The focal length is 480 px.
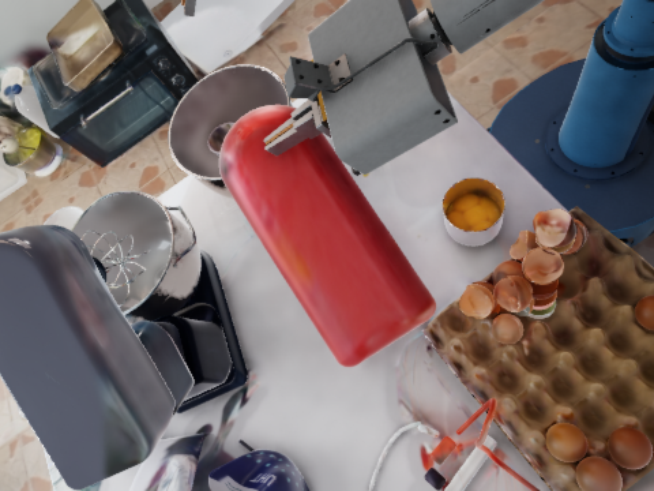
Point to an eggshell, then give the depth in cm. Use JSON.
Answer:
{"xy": [480, 302], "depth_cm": 67.5}

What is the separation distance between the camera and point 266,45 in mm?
2154

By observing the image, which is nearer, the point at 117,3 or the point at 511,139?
the point at 511,139

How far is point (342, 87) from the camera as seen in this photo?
0.375 meters

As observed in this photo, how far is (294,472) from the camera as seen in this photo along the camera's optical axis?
0.699 meters

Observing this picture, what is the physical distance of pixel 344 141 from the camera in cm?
36.2

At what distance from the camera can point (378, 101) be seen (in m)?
0.350

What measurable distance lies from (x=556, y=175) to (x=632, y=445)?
35.96 inches

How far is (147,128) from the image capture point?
6.866 feet

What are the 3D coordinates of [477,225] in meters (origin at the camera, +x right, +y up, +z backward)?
(0.240, 0.032, -0.773)

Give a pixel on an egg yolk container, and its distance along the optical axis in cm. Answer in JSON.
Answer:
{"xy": [463, 218], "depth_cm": 78.3}

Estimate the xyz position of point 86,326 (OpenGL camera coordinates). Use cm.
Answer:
(-25.3, -8.5, -49.7)

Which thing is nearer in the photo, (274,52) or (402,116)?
(402,116)

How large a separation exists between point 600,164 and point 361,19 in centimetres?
112.4

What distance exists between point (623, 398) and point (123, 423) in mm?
604

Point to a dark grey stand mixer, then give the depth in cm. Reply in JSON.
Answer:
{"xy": [36, 334], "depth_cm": 48.4}

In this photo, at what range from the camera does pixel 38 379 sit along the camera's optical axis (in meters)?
0.493

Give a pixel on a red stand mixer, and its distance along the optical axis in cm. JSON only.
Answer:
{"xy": [375, 299], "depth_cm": 47.7}

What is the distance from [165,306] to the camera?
0.741 m

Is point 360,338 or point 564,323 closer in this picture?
point 360,338

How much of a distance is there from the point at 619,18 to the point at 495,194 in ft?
1.633
